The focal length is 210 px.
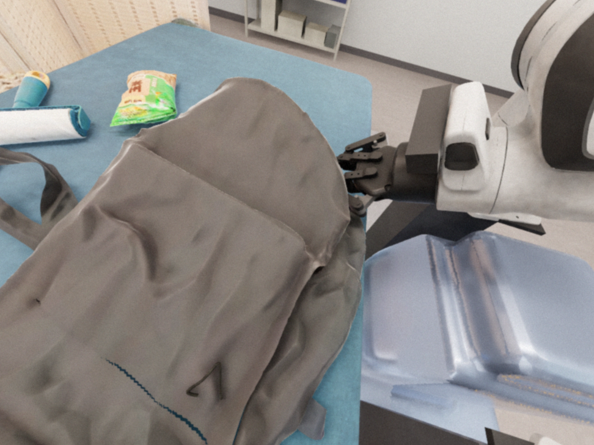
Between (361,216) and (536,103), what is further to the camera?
(361,216)

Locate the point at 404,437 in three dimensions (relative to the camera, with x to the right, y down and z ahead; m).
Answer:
(0.164, 0.326, 0.322)

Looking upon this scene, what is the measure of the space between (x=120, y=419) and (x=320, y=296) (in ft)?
0.676

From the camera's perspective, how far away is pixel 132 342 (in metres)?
0.203

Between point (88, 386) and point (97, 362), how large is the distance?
1.7cm

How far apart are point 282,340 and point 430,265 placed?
12.96 inches

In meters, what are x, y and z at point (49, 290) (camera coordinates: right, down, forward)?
(-0.249, 0.069, 0.214)

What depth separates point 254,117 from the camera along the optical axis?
0.256 meters

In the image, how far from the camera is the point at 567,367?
0.819 ft

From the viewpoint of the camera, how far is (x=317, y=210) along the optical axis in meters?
0.254

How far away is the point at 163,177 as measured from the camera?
0.241 m

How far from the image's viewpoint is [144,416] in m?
0.181

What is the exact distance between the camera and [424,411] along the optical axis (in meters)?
0.592

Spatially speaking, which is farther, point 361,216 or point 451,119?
point 361,216

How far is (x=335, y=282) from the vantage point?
9.99 inches

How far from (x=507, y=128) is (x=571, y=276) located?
0.317m

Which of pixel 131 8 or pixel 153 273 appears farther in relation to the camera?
pixel 131 8

